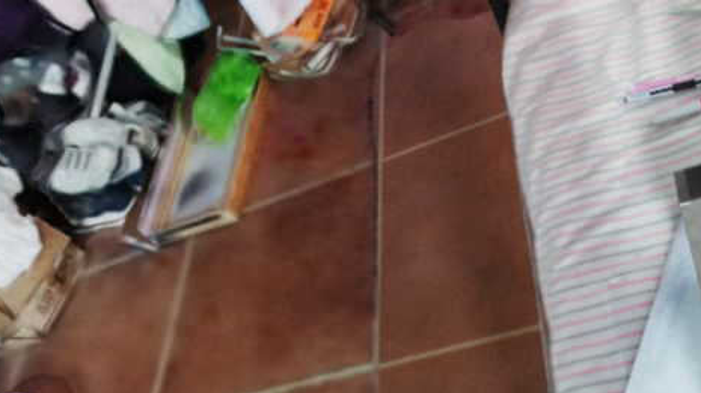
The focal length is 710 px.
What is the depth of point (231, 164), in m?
2.111
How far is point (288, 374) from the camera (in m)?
1.531
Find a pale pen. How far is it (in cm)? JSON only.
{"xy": [694, 9], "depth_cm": 88.0}
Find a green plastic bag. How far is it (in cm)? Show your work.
Position in the image: (219, 116)
Opposite edges: (203, 85), (241, 104)
Span in pixels = √((241 − 203)² + (104 − 85)²) = 42 px
True span ≈ 12.4 cm
Depth = focal length × true span ÷ span in pixels = 710 × 12.4 ÷ 42 = 209.6 cm
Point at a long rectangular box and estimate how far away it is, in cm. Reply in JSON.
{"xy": [211, 182], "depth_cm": 210.8}
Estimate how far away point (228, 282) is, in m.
1.815
